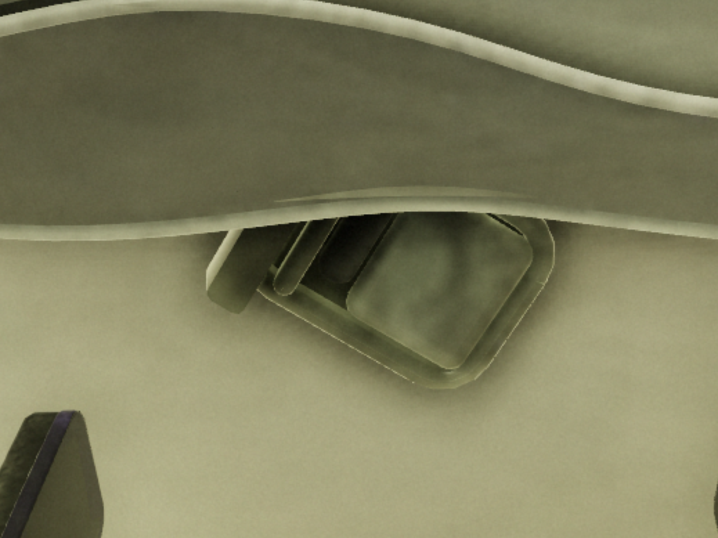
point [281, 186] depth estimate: 14 cm
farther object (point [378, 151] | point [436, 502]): point [436, 502]
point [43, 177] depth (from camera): 13 cm
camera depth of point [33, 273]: 18 cm
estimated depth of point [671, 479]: 19 cm
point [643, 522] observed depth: 19 cm
